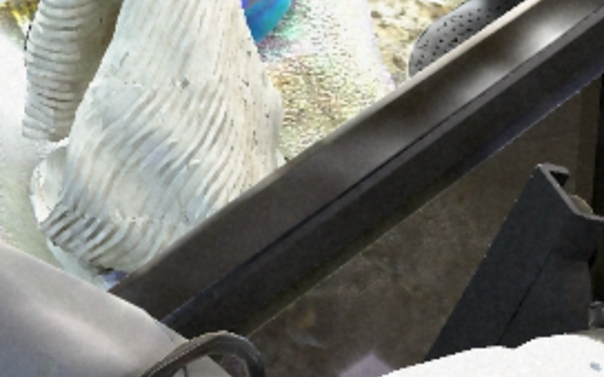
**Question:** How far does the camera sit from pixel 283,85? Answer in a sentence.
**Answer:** The z-distance from the camera to pixel 283,85 is 5.7 feet.

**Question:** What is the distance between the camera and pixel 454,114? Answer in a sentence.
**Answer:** Pixel 454,114 has a depth from the camera of 4.2 feet.

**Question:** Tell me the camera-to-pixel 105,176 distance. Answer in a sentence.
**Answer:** The distance from the camera to pixel 105,176 is 5.1 feet.

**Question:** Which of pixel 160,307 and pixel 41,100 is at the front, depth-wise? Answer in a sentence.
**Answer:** Of the two, pixel 160,307 and pixel 41,100, the one nearest the camera is pixel 160,307.

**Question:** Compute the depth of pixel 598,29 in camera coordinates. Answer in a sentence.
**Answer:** Looking through the camera, pixel 598,29 is about 4.4 feet away.

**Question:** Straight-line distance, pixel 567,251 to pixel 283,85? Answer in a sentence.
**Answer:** Taking depth into account, pixel 567,251 and pixel 283,85 are 1.8 feet apart.

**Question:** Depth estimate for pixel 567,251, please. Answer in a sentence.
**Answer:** From the viewpoint of this photo, pixel 567,251 is 3.9 feet away.

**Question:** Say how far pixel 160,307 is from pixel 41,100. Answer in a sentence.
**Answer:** The actual distance between pixel 160,307 and pixel 41,100 is close to 1.6 feet.

